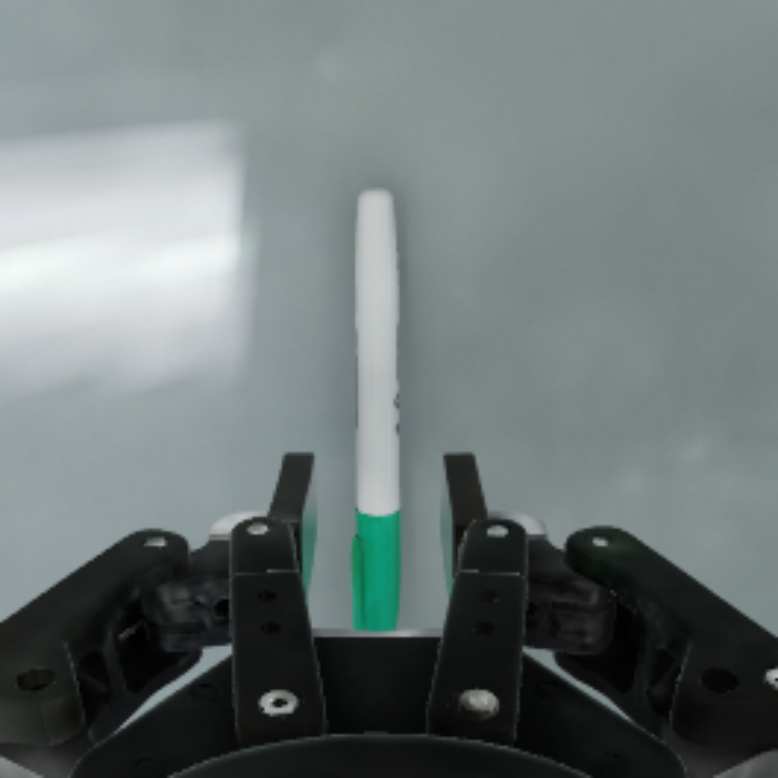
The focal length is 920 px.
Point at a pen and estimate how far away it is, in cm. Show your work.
Pixel: (368, 447)
Endpoints: (377, 188), (377, 516)
Apparent span = 516 − 188 = 328 px
Physical span ≈ 8.6 cm
Depth = focal length × physical span / apparent span = 920 × 8.6 / 328 = 24.1 cm
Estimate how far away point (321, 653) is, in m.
0.14
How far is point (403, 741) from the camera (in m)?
0.08
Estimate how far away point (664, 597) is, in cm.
14.6
